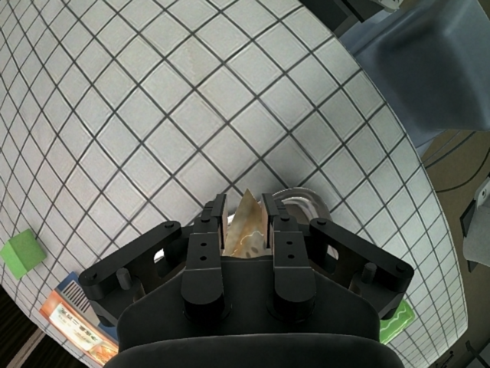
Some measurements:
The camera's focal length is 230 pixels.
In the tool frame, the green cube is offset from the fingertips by 0.31m left, 0.08m down and 0.02m forward.
